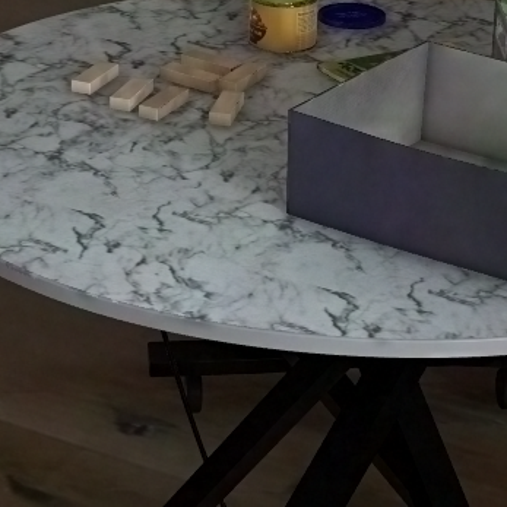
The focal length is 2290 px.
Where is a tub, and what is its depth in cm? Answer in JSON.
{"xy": [272, 22], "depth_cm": 279.2}
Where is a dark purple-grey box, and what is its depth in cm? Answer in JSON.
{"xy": [471, 176], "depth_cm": 217.9}
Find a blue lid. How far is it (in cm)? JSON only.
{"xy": [349, 15], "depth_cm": 292.9}
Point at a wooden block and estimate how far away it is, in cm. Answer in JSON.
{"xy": [173, 73], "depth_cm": 270.3}
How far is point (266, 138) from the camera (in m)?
2.543
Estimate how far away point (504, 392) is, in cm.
347.6
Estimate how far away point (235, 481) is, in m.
2.809
